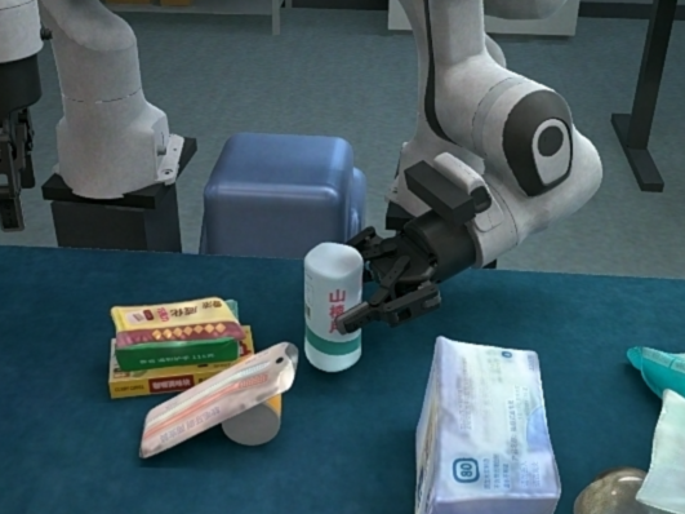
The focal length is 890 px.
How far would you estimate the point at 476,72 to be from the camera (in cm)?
95.0

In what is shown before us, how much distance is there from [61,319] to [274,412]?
33.4 cm

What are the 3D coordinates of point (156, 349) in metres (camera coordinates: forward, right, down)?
(0.895, -0.188, 0.093)

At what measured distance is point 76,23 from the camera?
1150 mm

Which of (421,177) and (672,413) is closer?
(672,413)

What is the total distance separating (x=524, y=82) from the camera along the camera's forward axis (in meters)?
0.911

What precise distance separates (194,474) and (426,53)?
58.9 cm

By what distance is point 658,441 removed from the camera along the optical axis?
0.741 m

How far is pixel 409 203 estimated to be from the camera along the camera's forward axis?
3.992 ft

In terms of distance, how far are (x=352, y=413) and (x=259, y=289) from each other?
9.79 inches

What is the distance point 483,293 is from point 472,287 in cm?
1.8

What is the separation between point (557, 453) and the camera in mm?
856

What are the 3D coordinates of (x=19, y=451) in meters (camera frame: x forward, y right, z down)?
(0.849, -0.310, 0.186)

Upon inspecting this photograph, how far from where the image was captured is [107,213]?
126.7 centimetres

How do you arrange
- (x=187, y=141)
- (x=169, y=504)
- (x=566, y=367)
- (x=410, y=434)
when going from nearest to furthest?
1. (x=169, y=504)
2. (x=410, y=434)
3. (x=566, y=367)
4. (x=187, y=141)

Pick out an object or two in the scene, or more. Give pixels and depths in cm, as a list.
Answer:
- pale lavender package (472, 415): 74.0 cm
- pale pink package (225, 400): 82.3 cm

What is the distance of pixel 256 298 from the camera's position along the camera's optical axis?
3.516 ft

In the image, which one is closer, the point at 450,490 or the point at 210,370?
the point at 450,490
